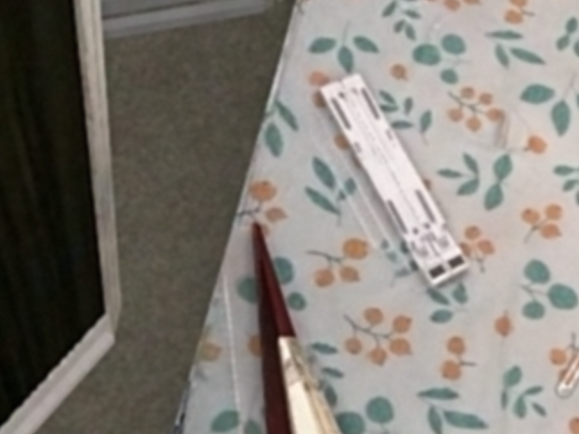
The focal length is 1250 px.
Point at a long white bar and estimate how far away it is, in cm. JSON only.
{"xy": [366, 140], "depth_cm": 146.9}
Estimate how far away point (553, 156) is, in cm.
151.3
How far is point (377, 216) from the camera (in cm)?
144.7
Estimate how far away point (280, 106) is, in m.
1.49
